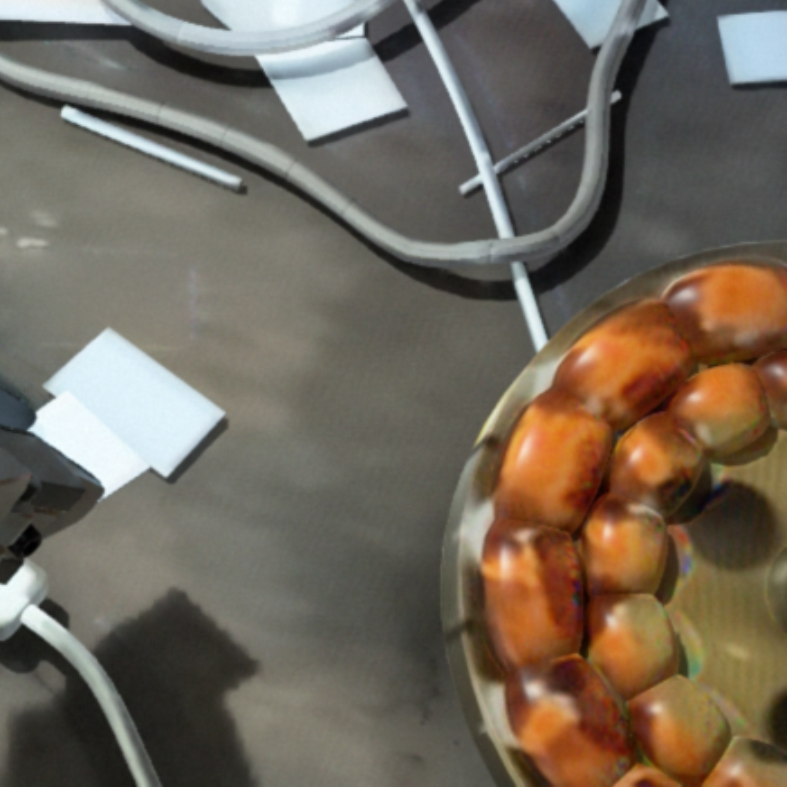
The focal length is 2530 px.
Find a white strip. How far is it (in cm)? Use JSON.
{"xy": [345, 98], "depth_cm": 52.8}
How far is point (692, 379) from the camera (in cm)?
44.3
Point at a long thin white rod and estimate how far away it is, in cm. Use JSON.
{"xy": [486, 170], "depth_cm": 51.6}
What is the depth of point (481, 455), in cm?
43.9
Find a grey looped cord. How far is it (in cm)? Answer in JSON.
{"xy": [403, 246], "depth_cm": 50.2}
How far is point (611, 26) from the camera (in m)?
0.538
